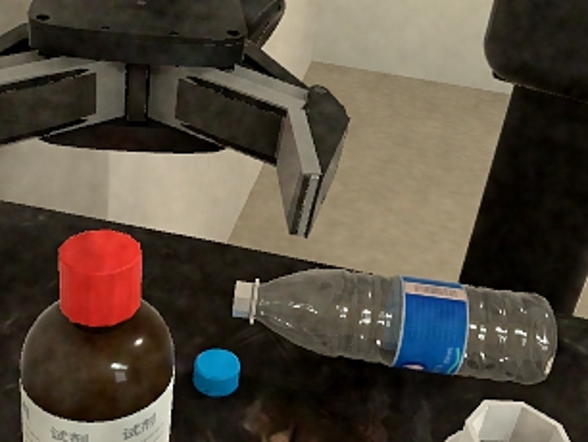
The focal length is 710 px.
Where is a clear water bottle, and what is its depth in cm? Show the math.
Location: (500, 337)
Edges: (234, 299), (557, 342)
Size in pixels = sqrt((557 - 234)^2 + (342 - 299)^2) = 326 px
Actual size: about 21.8 cm
Distance = focal length * actual size / size in pixels = 710 * 21.8 / 326 = 47.5 cm
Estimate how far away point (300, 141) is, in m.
0.238
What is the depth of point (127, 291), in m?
0.307
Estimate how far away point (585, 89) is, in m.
0.637
